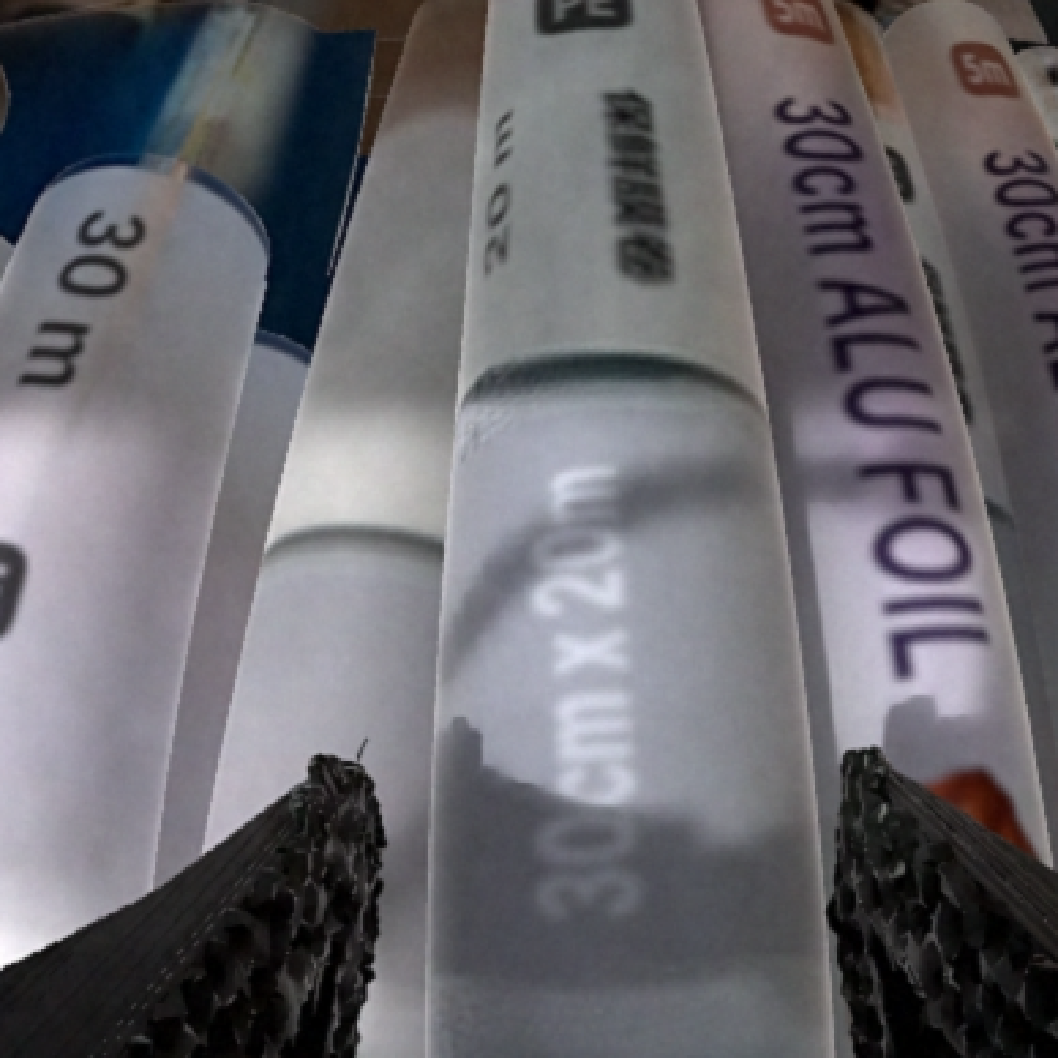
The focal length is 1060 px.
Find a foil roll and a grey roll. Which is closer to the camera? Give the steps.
Foil roll: at (1029, 246), depth: about 19.1 cm
Grey roll: at (587, 347), depth: about 12.8 cm
Comparison: 12.8 < 19.1
Closer to the camera: grey roll
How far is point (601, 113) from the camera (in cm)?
15.3
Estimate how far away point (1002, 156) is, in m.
0.206
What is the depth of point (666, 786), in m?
0.099
